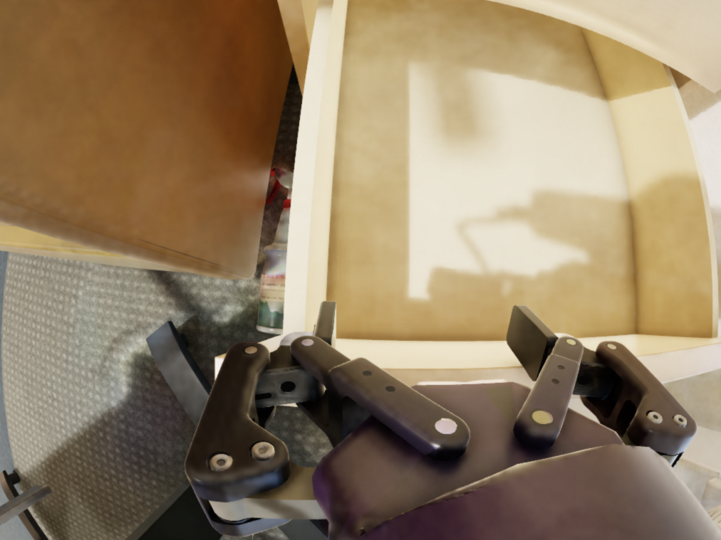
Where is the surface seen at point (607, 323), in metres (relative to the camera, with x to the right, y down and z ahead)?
(0.237, 0.051, 0.265)

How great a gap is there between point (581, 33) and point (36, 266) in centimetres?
129.9

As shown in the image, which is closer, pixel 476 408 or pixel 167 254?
pixel 476 408

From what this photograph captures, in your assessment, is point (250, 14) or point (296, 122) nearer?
point (250, 14)

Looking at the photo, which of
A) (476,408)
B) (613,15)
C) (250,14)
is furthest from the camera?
(250,14)

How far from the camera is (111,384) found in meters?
0.629

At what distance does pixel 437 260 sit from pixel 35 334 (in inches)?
41.81

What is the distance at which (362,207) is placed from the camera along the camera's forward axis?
27.5 cm

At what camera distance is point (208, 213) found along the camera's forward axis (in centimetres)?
35.0

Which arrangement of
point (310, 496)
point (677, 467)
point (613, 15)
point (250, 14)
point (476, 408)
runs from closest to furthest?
point (310, 496)
point (476, 408)
point (613, 15)
point (677, 467)
point (250, 14)

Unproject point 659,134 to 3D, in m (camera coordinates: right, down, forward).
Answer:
(0.288, -0.131, 0.219)

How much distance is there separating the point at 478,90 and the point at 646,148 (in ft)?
0.611

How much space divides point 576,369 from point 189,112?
0.346 metres

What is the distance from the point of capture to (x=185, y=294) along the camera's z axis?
653mm

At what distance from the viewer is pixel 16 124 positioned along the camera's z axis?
0.095m

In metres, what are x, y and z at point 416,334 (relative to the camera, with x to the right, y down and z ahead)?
(0.044, 0.051, 0.264)

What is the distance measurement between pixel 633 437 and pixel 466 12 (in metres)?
0.422

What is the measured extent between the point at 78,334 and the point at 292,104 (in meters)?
0.773

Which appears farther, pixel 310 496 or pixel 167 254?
pixel 167 254

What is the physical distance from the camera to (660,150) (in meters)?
0.221

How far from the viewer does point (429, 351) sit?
197 millimetres

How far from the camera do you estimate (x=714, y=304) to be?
0.545 ft

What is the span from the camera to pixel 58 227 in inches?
6.15
